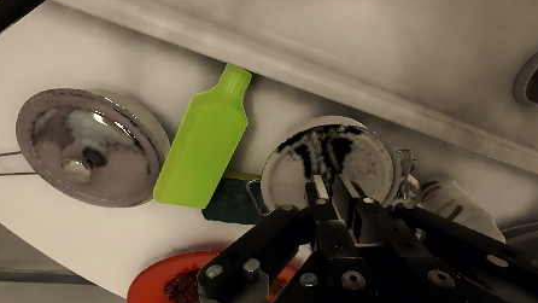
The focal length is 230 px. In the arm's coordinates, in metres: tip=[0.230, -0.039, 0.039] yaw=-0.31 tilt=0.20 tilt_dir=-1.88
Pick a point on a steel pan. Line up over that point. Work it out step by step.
Steel pan: at (118, 102)
Where the gripper would land: (326, 183)
Gap right in the image ≈ -0.147 m
Gap up in the image ≈ 0.055 m
Image right, in the arm's axes = (cos(yaw), sin(yaw)) = (cos(-0.31), sin(-0.31)) = (0.952, -0.305)
Image up, in the arm's axes = (-sin(yaw), cos(yaw)) = (0.305, 0.952)
Move = gap right * image right + gap up * image up = -0.147 * (0.952, -0.305) + 0.055 * (0.305, 0.952) = (-0.123, 0.097) m
New position = tip + move = (0.230, -0.039) + (-0.123, 0.097) = (0.107, 0.058) m
Distance to move = sqrt((-0.123)^2 + 0.097^2) = 0.157 m
Lined up before moving (within 0.02 m)? 0.157 >= 0.02, so no
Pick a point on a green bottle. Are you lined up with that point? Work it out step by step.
Green bottle: at (222, 133)
Where the gripper would land: (326, 183)
Gap right in the image ≈ -0.076 m
Gap up in the image ≈ 0.034 m
Image right, in the arm's axes = (cos(yaw), sin(yaw)) = (cos(-0.31), sin(-0.31)) = (0.952, -0.305)
Image up, in the arm's axes = (-sin(yaw), cos(yaw)) = (0.305, 0.952)
Move = gap right * image right + gap up * image up = -0.076 * (0.952, -0.305) + 0.034 * (0.305, 0.952) = (-0.062, 0.056) m
New position = tip + move = (0.230, -0.039) + (-0.062, 0.056) = (0.168, 0.017) m
Distance to move = sqrt((-0.062)^2 + 0.056^2) = 0.084 m
Lined up (within 0.02 m)? 0.084 >= 0.02, so no
